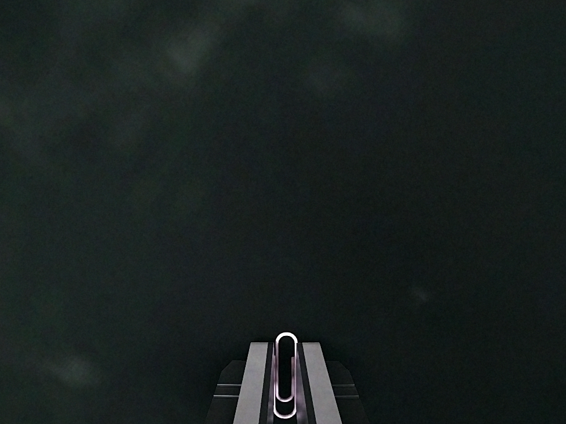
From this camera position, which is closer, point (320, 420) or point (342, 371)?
point (320, 420)

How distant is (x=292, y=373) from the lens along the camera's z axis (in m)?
0.097

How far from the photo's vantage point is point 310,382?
7.6 centimetres

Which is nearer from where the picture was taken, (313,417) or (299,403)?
(313,417)

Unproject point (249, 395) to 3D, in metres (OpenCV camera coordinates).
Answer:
(-0.007, 0.041, 0.071)

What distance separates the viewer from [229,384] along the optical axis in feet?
0.265

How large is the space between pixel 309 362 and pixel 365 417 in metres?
0.018

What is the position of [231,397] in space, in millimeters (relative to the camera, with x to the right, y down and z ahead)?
(-12, 45, 77)

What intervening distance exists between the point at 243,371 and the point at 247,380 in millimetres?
11

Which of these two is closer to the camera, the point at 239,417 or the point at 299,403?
the point at 239,417

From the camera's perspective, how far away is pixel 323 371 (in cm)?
8.0

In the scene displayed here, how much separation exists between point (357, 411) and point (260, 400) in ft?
0.072

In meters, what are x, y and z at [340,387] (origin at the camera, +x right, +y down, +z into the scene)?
(0.014, 0.044, 0.080)

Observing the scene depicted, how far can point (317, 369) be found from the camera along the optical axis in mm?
81

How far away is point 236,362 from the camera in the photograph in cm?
9.0

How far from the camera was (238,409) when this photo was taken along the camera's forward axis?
0.067 meters

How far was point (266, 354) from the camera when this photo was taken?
8.7cm

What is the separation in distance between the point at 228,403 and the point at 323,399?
0.072 feet

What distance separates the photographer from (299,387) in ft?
0.273

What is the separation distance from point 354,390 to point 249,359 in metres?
0.027
